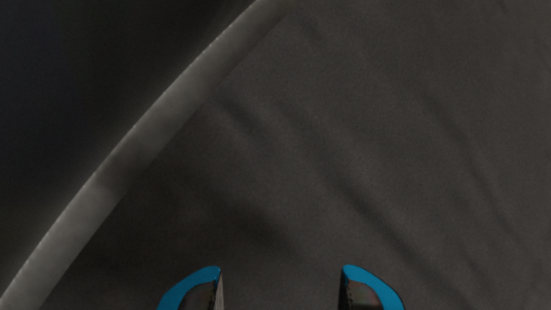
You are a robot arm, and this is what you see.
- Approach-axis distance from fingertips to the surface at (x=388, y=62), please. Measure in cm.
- Approx. 23.7 centimeters
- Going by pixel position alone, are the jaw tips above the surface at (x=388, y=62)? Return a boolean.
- False
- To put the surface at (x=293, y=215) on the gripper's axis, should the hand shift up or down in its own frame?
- Down
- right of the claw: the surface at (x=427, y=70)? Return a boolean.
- True
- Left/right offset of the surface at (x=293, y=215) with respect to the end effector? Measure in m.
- 0.013 meters right
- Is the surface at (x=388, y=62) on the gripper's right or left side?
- Right
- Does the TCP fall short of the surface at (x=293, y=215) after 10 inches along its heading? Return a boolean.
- False
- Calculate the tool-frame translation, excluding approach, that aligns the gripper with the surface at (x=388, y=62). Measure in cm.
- 10.6 centimeters right; 8.6 centimeters up
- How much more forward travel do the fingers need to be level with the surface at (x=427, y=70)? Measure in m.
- Approx. 0.254 meters
